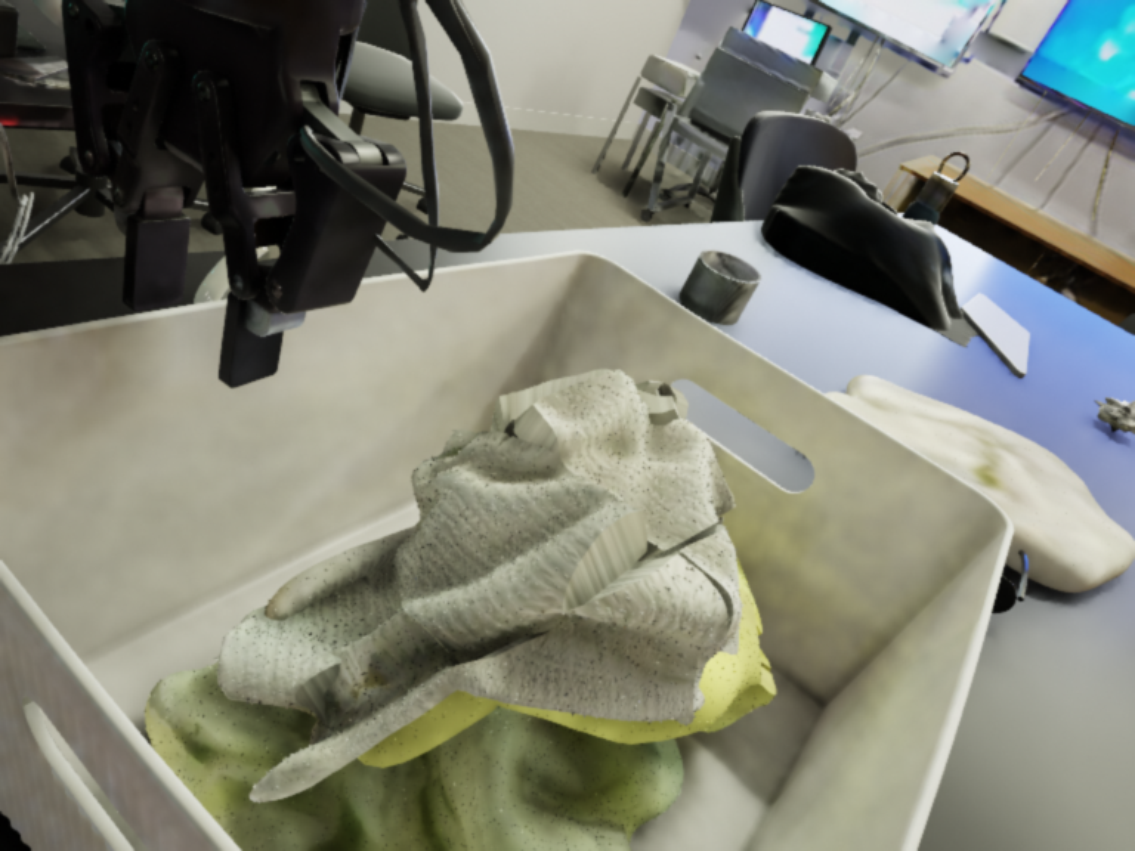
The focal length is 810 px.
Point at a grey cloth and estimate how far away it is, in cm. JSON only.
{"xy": [550, 575], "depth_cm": 25.7}
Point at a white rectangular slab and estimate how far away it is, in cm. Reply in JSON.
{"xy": [983, 318], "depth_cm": 144.3}
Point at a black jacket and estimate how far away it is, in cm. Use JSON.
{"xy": [869, 244], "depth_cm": 128.6}
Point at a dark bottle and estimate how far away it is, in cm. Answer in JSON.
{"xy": [919, 209], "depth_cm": 167.0}
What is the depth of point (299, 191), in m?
0.24
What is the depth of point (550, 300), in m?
0.50
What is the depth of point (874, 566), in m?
0.46
